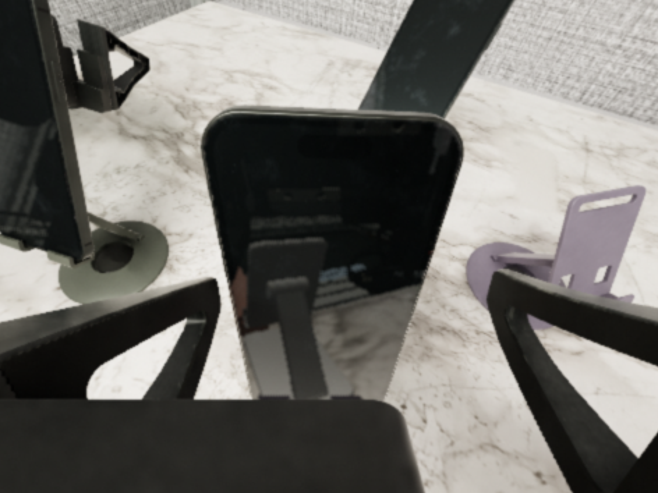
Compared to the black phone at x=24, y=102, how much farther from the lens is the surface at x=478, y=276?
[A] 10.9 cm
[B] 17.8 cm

[A] 10.9 cm

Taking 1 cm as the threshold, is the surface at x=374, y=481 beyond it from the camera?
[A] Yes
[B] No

[A] Yes

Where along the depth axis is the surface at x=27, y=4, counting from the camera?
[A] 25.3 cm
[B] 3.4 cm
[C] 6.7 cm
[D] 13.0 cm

[D] 13.0 cm

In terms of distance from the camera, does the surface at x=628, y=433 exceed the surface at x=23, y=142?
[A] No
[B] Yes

[B] Yes

